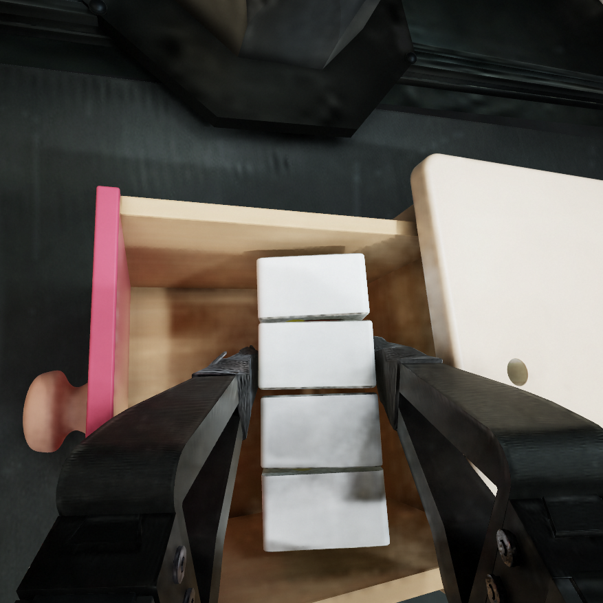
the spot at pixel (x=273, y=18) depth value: 199 mm
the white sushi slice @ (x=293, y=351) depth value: 130 mm
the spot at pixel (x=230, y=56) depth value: 218 mm
